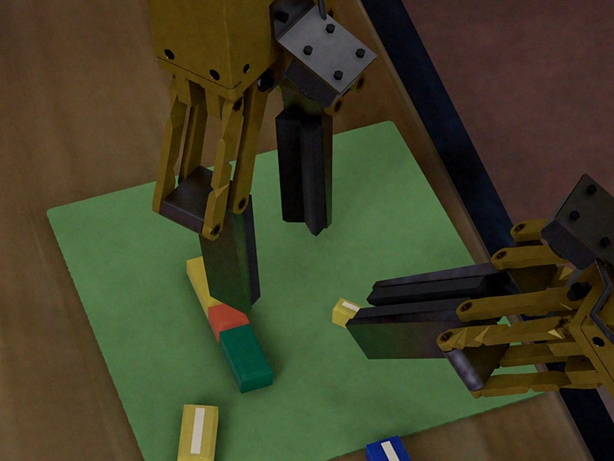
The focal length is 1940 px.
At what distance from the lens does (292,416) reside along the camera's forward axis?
911mm

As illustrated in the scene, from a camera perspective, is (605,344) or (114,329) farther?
(114,329)

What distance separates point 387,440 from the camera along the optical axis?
0.891 metres

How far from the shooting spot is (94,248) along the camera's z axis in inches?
38.45

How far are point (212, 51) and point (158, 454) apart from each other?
0.716ft

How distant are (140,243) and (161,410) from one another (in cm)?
10.5

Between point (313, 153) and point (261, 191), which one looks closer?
point (313, 153)

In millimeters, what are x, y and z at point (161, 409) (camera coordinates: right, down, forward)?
(-68, 84, 912)

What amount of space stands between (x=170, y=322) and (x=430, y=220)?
148 mm

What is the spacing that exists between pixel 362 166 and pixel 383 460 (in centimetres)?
19.3

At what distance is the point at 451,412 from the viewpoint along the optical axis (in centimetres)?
91.5

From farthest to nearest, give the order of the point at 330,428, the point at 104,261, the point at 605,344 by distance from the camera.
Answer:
the point at 104,261, the point at 330,428, the point at 605,344

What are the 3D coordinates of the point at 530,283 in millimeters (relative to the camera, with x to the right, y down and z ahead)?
(97, 23, 839)

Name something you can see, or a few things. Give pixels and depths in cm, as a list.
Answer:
- yellow brick (195,419): 89.3 cm

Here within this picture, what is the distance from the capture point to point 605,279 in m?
0.753

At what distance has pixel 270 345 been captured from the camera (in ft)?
3.079

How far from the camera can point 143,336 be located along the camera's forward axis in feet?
3.084

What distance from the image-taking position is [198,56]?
774mm
